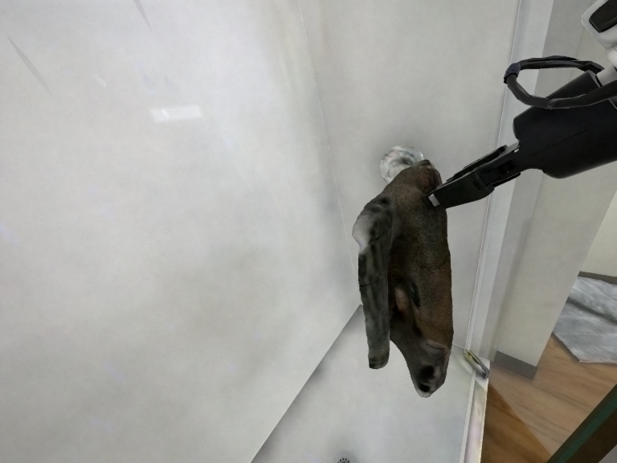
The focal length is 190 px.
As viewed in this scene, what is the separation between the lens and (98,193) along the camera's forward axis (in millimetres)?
434

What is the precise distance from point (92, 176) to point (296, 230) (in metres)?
0.651

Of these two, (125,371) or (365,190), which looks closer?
(125,371)

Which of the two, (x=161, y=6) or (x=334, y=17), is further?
(x=334, y=17)

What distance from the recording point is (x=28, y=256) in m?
0.379

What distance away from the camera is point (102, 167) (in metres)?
0.434

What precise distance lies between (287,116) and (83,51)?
21.70 inches

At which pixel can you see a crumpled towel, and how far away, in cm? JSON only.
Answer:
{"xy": [413, 251], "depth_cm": 29.1}

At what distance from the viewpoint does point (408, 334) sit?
39.2 centimetres

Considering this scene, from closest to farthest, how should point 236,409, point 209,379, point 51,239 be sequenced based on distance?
point 51,239
point 209,379
point 236,409

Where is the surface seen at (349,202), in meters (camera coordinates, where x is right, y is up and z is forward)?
(0.235, 0.162, 1.061)

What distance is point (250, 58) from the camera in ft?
2.103

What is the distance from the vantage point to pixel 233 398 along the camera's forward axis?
0.760m

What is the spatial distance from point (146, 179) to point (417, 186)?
2.067 ft

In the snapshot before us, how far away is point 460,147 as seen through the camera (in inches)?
25.19

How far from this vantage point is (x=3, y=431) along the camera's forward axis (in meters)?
0.383

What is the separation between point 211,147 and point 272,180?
0.797 ft

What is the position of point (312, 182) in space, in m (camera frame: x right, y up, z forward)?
(0.022, 0.246, 0.932)
